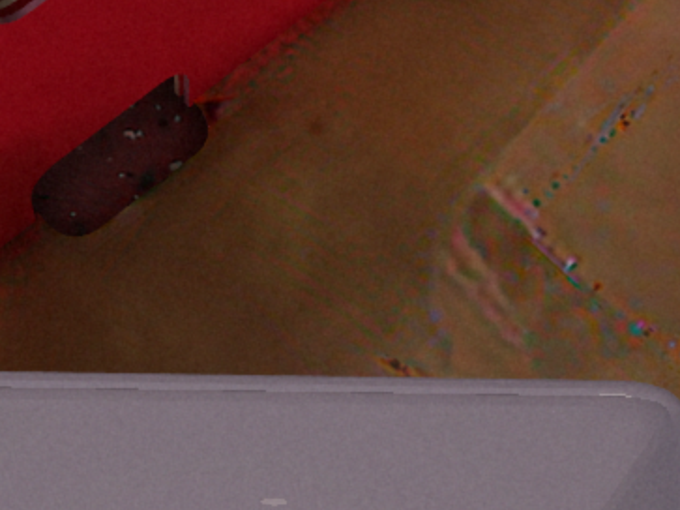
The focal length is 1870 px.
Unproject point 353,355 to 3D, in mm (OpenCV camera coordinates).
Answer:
(3, 20, 372)

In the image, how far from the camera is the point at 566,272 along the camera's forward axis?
0.38m

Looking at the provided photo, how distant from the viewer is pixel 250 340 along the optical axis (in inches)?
14.65

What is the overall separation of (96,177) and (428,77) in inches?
2.86

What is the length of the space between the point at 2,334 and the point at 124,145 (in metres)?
0.05

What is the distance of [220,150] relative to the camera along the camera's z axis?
1.271 feet

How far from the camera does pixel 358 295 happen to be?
37.7 centimetres

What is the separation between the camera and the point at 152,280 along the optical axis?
376 mm

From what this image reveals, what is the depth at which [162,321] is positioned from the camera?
37.2cm

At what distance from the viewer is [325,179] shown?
1.268 ft

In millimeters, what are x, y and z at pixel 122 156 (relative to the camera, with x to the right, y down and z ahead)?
(-45, -21, 389)

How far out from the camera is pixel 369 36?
1.312ft

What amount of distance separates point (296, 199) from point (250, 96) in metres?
0.03

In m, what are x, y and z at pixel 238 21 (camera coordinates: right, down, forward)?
(-0.020, -0.047, 0.378)

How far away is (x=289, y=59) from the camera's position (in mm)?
397
